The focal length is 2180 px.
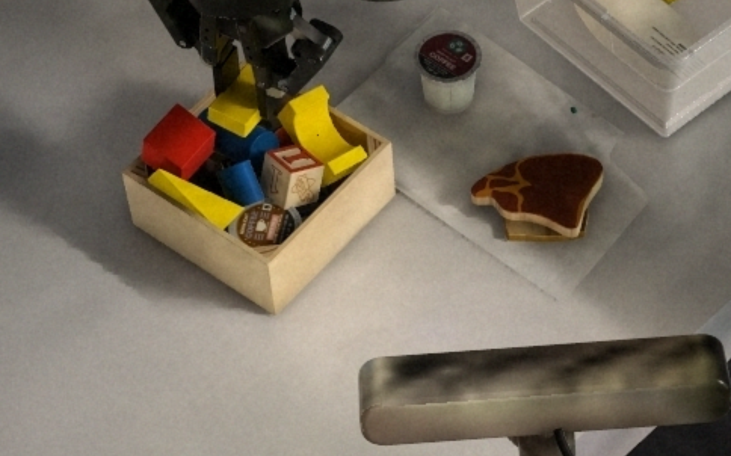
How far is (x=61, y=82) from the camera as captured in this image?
5.374ft

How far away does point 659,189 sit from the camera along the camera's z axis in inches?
61.16

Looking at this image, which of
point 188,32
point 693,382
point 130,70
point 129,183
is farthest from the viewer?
point 130,70

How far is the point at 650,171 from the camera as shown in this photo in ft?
5.130

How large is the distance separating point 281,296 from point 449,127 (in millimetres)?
194

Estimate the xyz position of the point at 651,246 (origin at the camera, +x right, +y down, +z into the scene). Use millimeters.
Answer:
(200, 13, 1524)

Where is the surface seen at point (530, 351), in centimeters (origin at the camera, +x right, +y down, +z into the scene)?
(7.8, 5.8, 102.5)

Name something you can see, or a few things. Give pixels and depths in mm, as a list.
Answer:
- coffee pod [435, 59]: 1572 mm
- toy steak [524, 186]: 1532 mm
- yellow arch block [313, 118]: 1517 mm
- alphabet block [292, 166]: 1487 mm
- wooden crate [219, 249]: 1488 mm
- red block [171, 142]: 1490 mm

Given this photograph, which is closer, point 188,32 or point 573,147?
point 188,32

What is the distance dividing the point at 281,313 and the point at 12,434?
19.9 cm

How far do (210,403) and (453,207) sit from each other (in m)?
0.229

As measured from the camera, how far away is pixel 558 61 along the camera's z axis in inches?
64.14

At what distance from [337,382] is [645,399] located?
0.484 m

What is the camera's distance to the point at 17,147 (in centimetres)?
160.3

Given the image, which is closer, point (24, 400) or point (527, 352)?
point (527, 352)

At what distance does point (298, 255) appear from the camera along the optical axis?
1.483m

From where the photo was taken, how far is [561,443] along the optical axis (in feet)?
3.334

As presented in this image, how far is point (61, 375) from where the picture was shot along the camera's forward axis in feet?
4.865
